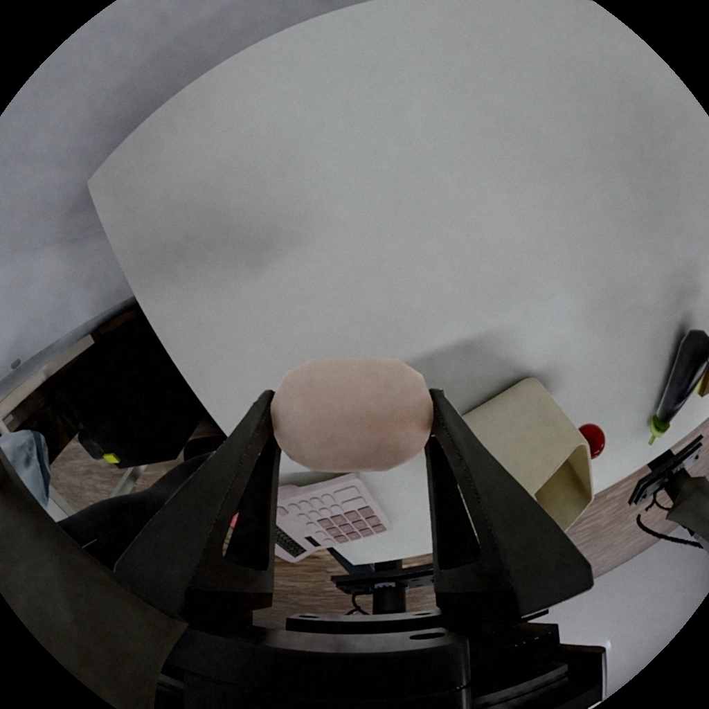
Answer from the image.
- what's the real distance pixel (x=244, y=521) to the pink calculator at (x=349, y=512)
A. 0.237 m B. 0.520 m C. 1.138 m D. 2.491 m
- A.
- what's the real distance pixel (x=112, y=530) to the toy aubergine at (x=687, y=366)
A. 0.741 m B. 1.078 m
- A.
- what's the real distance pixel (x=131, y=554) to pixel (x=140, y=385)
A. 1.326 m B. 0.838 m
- B.
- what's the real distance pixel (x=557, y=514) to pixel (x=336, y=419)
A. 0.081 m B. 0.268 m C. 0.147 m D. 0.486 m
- B.
